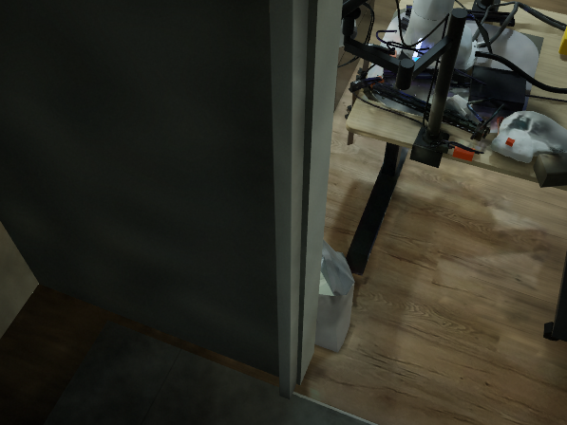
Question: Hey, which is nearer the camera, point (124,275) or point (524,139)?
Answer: Point (524,139).

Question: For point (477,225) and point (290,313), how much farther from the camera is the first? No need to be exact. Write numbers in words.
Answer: Ninety-three centimetres.

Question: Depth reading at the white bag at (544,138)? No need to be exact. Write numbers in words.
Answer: One hundred seventy-five centimetres.

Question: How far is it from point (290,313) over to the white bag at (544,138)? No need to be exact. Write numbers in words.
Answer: Eighty-one centimetres.

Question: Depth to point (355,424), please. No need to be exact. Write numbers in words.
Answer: Two hundred twenty centimetres.

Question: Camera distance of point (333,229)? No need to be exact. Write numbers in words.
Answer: Two hundred sixty-four centimetres.

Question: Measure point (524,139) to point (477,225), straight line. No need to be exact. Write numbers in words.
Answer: Ninety-four centimetres.

